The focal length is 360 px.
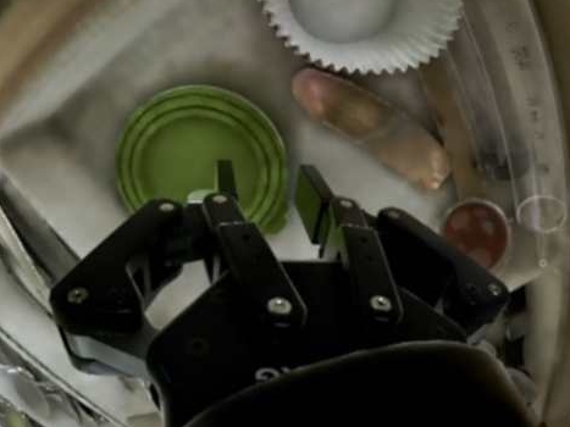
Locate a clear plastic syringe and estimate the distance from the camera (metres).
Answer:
[533,157], 0.129 metres

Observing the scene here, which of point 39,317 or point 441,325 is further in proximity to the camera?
point 39,317

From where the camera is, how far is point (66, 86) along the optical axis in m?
0.14

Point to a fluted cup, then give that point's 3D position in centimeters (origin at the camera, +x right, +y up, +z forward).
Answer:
(388, 17), at (4.8, 8.3, 13.7)

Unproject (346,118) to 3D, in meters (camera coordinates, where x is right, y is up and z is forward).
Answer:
(0.031, 0.047, 0.176)

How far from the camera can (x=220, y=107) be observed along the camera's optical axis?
16.6cm

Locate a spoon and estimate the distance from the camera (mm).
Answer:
[33, 398], 273 mm

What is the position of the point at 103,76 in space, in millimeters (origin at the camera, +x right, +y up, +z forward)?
(-89, 72, 158)

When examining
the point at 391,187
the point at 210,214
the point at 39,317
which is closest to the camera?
the point at 210,214

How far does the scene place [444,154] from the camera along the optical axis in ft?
0.61

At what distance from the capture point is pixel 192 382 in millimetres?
63

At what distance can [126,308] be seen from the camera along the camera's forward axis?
0.07m

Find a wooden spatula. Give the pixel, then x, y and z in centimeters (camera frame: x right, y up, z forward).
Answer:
(448, 109), at (8.8, 5.4, 17.4)

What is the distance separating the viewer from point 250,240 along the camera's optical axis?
0.10m

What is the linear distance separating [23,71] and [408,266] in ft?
0.60

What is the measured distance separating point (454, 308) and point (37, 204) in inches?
7.11

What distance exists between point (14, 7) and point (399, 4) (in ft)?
0.47

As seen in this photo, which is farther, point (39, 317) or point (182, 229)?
point (39, 317)

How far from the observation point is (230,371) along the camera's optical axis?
0.07 m

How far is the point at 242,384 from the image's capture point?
6.5 centimetres

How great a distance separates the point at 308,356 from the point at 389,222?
0.07 m
